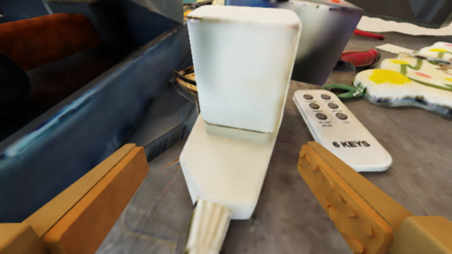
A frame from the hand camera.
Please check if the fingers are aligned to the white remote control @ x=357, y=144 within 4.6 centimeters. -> Nope
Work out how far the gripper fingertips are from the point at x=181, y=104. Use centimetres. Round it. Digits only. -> 7
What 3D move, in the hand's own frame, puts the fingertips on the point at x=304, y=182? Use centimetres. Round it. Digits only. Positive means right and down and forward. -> (5, 3, 1)
